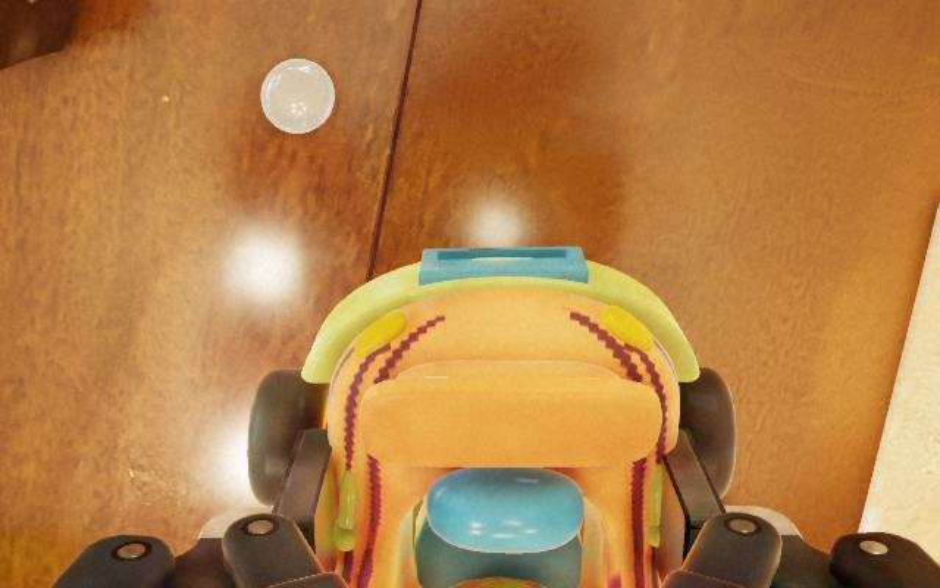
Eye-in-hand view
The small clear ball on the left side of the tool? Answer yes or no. Yes
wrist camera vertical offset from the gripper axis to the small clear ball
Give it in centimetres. up by 6.7
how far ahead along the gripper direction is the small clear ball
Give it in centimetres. 8.5
